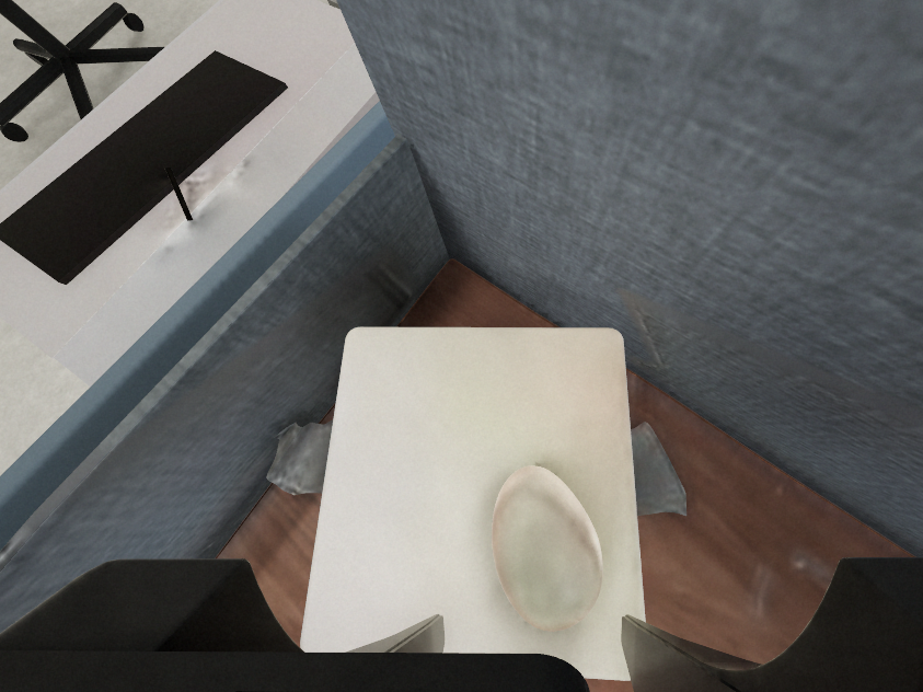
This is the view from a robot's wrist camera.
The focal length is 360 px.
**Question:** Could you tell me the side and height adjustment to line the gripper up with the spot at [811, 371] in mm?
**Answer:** Right by 128 mm, up by 76 mm

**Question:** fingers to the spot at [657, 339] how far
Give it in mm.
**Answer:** 167 mm

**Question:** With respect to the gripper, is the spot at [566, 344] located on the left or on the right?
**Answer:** Right

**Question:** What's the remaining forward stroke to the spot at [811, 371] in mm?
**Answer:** 57 mm

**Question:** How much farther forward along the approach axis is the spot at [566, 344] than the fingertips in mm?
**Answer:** 78 mm

